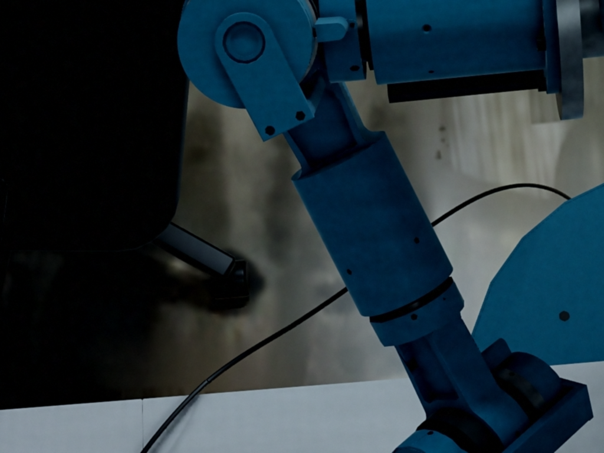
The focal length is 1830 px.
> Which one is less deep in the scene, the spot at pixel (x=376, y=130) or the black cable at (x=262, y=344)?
The black cable at (x=262, y=344)
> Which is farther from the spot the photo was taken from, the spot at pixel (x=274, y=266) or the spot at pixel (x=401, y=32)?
The spot at pixel (x=274, y=266)
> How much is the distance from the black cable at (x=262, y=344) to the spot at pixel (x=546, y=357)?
1.7 feet
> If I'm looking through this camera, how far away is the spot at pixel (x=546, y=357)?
7.2 feet
